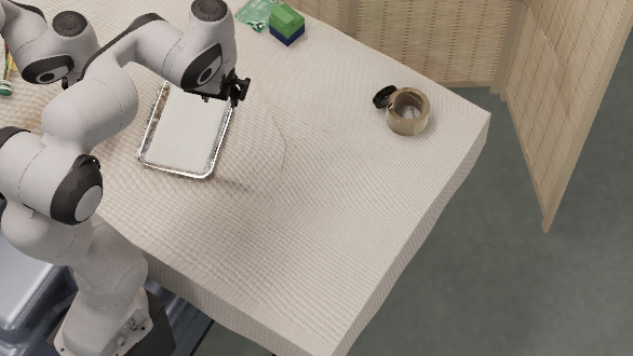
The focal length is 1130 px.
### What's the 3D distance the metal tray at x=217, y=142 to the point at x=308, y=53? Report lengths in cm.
34 cm

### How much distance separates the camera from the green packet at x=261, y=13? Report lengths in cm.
286 cm

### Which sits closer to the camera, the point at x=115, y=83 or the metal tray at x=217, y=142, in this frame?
The point at x=115, y=83

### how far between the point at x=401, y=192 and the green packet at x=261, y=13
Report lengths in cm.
61 cm

